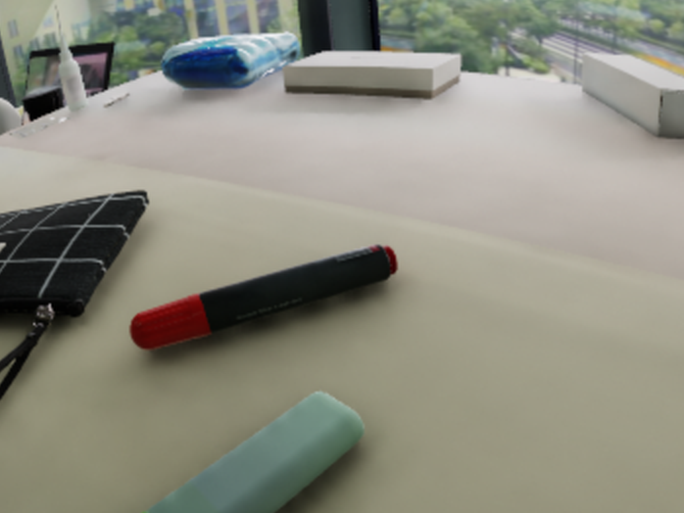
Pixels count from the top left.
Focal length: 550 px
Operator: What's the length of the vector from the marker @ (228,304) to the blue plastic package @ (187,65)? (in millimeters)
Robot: 549 mm
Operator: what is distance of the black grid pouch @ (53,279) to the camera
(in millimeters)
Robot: 278 mm
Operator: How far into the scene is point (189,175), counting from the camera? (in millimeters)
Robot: 434 mm
